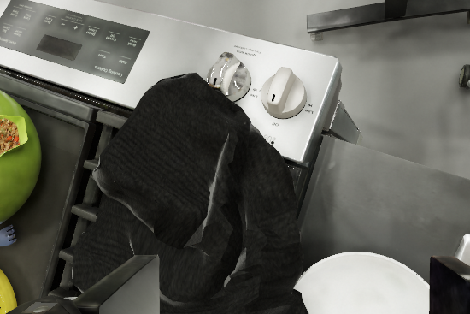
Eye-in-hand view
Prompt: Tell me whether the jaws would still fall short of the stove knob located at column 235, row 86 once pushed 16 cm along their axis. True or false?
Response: True

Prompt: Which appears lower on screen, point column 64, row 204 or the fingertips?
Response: The fingertips

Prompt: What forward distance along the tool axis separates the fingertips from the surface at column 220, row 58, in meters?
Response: 0.281 m

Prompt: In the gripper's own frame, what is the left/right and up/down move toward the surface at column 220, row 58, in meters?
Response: Left: 0.073 m, up: 0.139 m

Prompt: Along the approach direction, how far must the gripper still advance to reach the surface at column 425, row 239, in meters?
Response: 0.305 m

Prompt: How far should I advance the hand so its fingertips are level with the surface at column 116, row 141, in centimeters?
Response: 29.0 cm

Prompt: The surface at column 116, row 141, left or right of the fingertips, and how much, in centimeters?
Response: Left: 19.4 cm

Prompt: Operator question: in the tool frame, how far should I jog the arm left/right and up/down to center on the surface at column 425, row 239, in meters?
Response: Right: 0.168 m, down: 0.069 m

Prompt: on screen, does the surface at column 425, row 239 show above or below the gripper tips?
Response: Above

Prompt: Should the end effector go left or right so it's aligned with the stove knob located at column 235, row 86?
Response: Left

